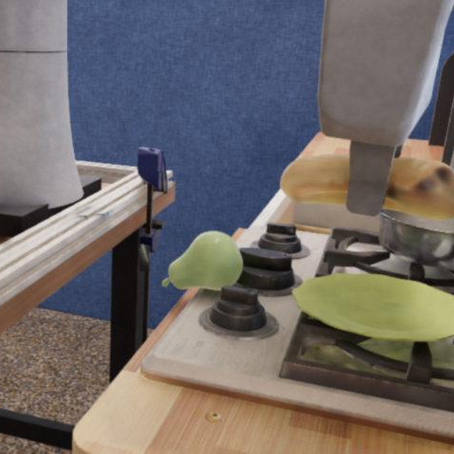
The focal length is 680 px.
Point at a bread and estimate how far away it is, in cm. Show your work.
Location: (415, 178)
Edges: (419, 216), (431, 159)
Size in the image = √((431 − 419)² + (216 − 159)²) = 58 px
Actual size ≈ 3.0 cm
Depth = focal length × actual size ÷ size in the image = 680 × 3.0 ÷ 58 = 35.2 cm
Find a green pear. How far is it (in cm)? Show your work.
Location: (213, 248)
Edges: (177, 259), (242, 261)
Size in the image = √((242 − 177)² + (261 − 259)²) = 65 px
Actual size ≈ 4.6 cm
Depth = focal length × actual size ÷ size in the image = 680 × 4.6 ÷ 65 = 48.1 cm
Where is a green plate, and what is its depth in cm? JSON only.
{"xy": [332, 305], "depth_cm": 39.5}
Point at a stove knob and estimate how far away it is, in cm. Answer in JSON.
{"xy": [260, 276], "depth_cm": 47.2}
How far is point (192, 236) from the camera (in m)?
1.494
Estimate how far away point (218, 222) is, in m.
1.465
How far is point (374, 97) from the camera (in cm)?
26.7
